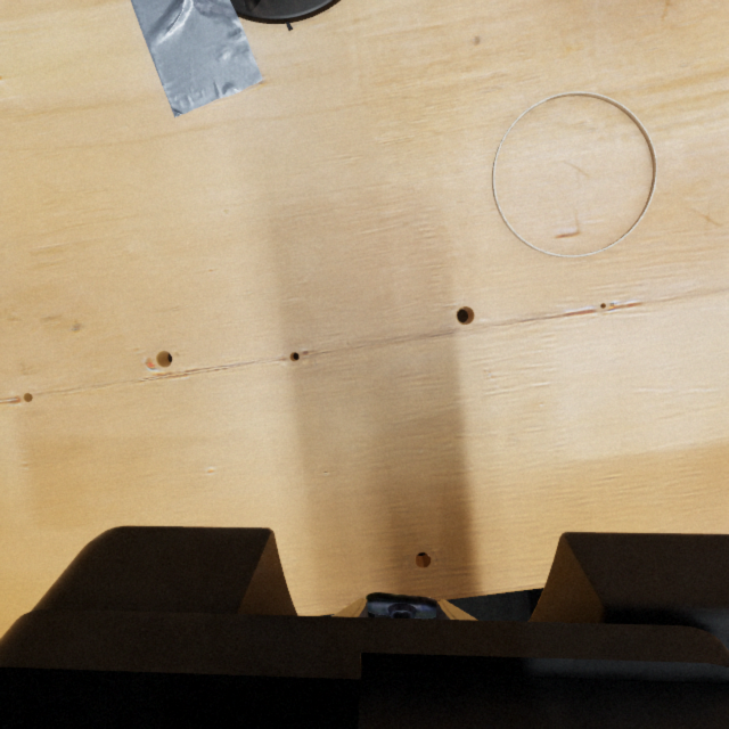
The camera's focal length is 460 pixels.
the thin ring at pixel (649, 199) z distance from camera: 0.23 m
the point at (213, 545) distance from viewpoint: 0.05 m
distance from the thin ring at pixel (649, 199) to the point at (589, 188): 0.03 m
